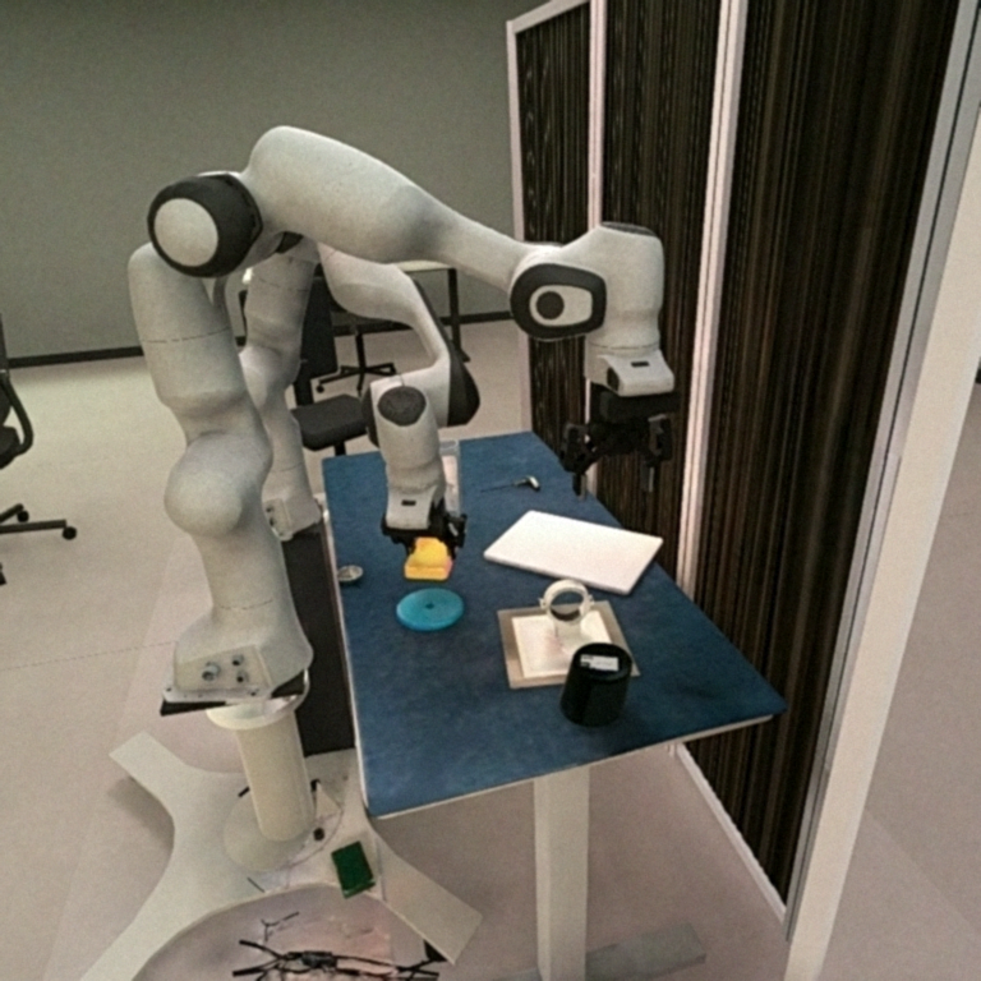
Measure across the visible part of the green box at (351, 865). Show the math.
Physical size ≈ 10.4 cm
Opposite edges: (345, 845), (360, 892)
Apparent size = √((360 - 345)² + (892 - 845)²) = 49 px
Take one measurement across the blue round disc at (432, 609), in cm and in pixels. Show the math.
Physical size ≈ 11.5 cm
Opposite edges: (397, 609), (463, 609)
Apparent size = 463 - 397 = 66 px
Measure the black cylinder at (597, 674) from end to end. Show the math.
Physical size ≈ 11.7 cm
Opposite edges: (585, 726), (606, 642)
Apparent size = √((606 - 585)² + (726 - 642)²) = 87 px
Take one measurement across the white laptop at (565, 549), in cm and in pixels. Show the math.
Physical size ≈ 29.7 cm
Opposite edges: (502, 535), (646, 567)
Apparent size = √((646 - 502)² + (567 - 535)²) = 148 px
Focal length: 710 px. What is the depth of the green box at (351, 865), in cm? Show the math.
Depth = focal length · physical size / apparent size = 710 · 10.4 / 49 = 150.7 cm
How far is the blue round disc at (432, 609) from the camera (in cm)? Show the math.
Depth = focal length · physical size / apparent size = 710 · 11.5 / 66 = 123.7 cm
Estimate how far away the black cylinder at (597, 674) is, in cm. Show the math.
Depth = focal length · physical size / apparent size = 710 · 11.7 / 87 = 95.5 cm
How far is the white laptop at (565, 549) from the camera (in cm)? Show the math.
Depth = focal length · physical size / apparent size = 710 · 29.7 / 148 = 142.5 cm
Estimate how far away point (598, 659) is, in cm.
97.0
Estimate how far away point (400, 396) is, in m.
1.00
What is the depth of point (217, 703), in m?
1.04
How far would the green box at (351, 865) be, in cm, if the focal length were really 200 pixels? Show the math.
Depth = focal length · physical size / apparent size = 200 · 10.4 / 49 = 42.4 cm
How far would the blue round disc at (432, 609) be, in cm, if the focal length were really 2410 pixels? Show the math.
Depth = focal length · physical size / apparent size = 2410 · 11.5 / 66 = 419.9 cm
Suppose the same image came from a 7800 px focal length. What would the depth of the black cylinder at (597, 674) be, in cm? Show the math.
Depth = focal length · physical size / apparent size = 7800 · 11.7 / 87 = 1049.0 cm
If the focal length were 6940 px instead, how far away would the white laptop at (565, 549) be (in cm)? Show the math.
Depth = focal length · physical size / apparent size = 6940 · 29.7 / 148 = 1392.7 cm
